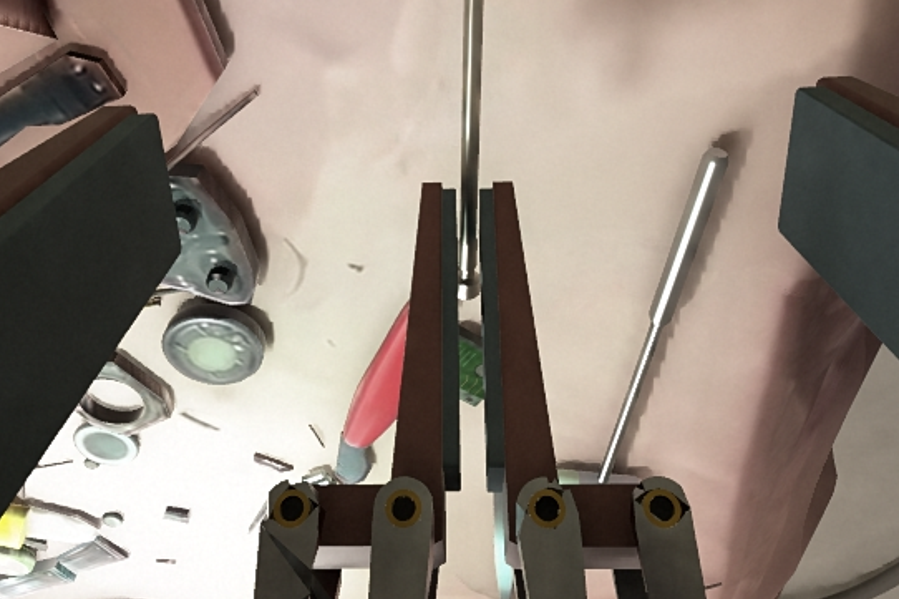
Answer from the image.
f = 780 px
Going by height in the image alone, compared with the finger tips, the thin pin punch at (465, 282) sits lower.
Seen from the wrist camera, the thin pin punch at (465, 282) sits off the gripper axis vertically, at 6 cm down.
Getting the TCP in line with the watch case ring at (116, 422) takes 12 cm to the left and 15 cm down.
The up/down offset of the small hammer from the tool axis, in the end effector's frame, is 6 cm down.
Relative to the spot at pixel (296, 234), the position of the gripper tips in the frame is higher.
